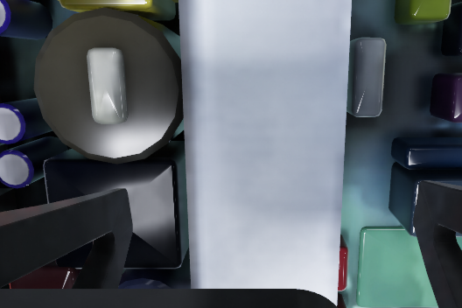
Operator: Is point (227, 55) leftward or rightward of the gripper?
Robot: Left
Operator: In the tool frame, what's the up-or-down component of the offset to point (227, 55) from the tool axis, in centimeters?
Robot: 3.5 cm up
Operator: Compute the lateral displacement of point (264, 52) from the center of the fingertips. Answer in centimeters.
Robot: 0.2 cm to the left
